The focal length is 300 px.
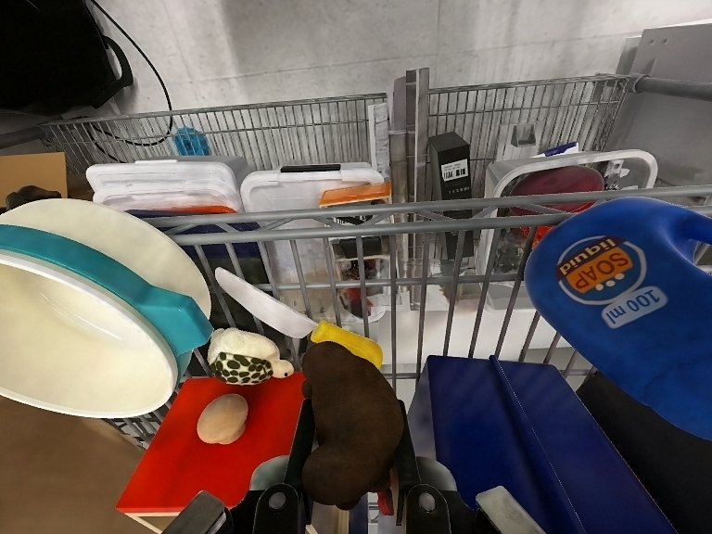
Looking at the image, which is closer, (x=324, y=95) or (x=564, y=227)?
(x=564, y=227)

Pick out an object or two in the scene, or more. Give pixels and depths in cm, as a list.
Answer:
- blue detergent bottle (651, 292): 11.1 cm
- white toy (253, 360): 20.6 cm
- brown animal plush toy (345, 466): 9.4 cm
- white round container (130, 302): 13.5 cm
- knife (302, 324): 20.9 cm

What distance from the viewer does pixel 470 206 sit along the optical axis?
0.182 meters

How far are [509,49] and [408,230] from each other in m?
0.805

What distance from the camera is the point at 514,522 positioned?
0.257 ft

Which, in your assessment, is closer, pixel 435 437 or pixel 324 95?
pixel 435 437

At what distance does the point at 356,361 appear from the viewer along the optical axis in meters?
0.124

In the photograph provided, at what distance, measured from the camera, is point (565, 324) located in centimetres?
13.7

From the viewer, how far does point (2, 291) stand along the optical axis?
0.180 metres

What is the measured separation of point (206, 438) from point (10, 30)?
83.6 cm

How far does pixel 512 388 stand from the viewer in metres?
0.208

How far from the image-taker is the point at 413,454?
104 mm

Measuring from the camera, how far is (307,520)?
0.331ft

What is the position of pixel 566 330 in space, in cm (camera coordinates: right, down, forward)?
(9.6, 2.9, 13.7)

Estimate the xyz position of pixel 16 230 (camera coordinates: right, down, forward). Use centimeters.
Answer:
(-14.3, -1.5, 12.6)

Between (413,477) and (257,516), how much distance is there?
4.8 cm

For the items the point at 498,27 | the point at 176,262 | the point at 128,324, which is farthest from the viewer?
the point at 498,27

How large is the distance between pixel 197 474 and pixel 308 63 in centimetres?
83.6
